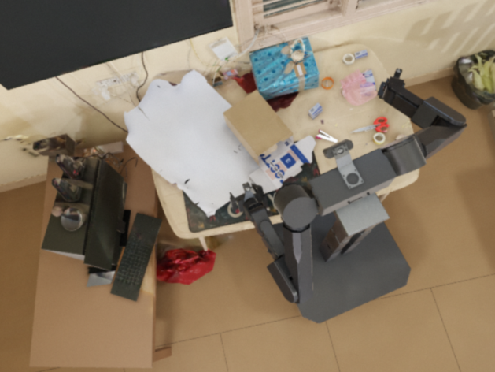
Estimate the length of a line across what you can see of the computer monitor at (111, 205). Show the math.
Physical size ≈ 48.1 cm
Opposite edges: (102, 268), (117, 171)
Apparent size = √((117 - 102)² + (268 - 171)²) = 98 px
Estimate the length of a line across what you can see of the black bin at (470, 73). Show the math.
Physical size ≈ 32.8 cm
Opposite edges: (476, 53), (476, 109)
Apparent size = 109 - 53 = 56 px
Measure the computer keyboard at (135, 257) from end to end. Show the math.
Physical size ≈ 43.6 cm
Opposite edges: (123, 296), (150, 216)
Apparent size = √((150 - 123)² + (296 - 216)²) = 84 px
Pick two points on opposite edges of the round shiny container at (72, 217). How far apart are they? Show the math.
Physical size ≈ 10.4 cm
Opposite edges: (72, 207), (72, 230)
Apparent size = 230 - 207 = 23 px
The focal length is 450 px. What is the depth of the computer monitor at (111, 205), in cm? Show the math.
Depth = focal length × physical size / apparent size = 450 × 48.1 / 98 = 220.9 cm
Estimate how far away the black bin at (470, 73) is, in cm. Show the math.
Depth = focal length × physical size / apparent size = 450 × 32.8 / 56 = 263.6 cm
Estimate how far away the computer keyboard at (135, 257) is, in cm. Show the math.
Depth = focal length × physical size / apparent size = 450 × 43.6 / 84 = 233.6 cm
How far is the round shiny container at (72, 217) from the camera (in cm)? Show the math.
Depth = focal length × physical size / apparent size = 450 × 10.4 / 23 = 203.5 cm
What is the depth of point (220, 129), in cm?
217.3
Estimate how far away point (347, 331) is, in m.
2.515
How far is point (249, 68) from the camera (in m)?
2.283
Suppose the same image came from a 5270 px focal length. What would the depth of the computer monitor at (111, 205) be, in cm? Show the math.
Depth = focal length × physical size / apparent size = 5270 × 48.1 / 98 = 2586.6 cm
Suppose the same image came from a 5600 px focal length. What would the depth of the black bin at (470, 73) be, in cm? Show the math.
Depth = focal length × physical size / apparent size = 5600 × 32.8 / 56 = 3280.0 cm
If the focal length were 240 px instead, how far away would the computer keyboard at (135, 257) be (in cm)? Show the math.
Depth = focal length × physical size / apparent size = 240 × 43.6 / 84 = 124.6 cm
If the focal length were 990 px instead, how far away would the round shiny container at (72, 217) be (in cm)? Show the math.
Depth = focal length × physical size / apparent size = 990 × 10.4 / 23 = 447.7 cm
